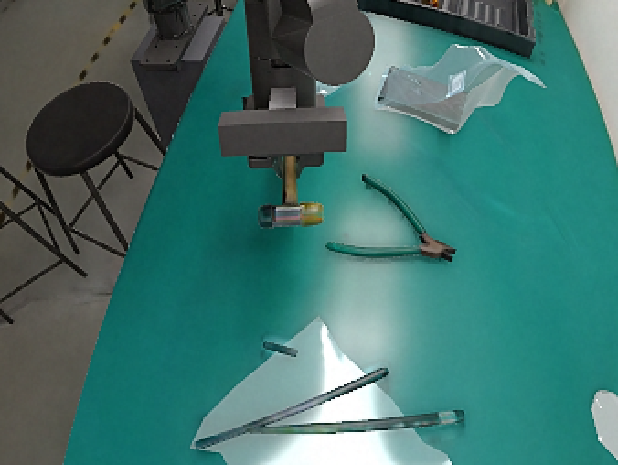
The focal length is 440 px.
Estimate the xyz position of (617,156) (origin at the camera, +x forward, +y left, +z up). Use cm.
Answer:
(61.0, -51.2, 12.9)

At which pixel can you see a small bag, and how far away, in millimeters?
(607, 423), 407 millimeters

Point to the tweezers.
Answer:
[401, 423]

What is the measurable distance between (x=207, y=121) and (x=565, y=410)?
0.615 metres

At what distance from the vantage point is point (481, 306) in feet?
1.620

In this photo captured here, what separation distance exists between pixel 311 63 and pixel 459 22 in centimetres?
59.5

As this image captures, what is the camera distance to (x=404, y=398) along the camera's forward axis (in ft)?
1.452

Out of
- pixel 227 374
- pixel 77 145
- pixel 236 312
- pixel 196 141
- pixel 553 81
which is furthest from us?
pixel 77 145

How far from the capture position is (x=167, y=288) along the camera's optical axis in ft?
1.645

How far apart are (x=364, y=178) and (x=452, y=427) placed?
320 millimetres

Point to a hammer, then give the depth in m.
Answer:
[302,213], 0.441 m

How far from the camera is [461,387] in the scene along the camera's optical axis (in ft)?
1.468

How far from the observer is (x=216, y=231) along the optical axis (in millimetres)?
539

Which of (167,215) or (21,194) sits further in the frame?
(21,194)

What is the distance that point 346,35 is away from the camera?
27.8cm

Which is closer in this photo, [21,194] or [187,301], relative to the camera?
[187,301]

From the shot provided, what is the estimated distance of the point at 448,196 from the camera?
0.569 metres

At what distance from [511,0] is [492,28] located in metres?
0.213

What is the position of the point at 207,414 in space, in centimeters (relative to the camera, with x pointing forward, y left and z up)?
(43.1, 10.5, -19.1)

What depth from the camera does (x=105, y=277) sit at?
1.470 m
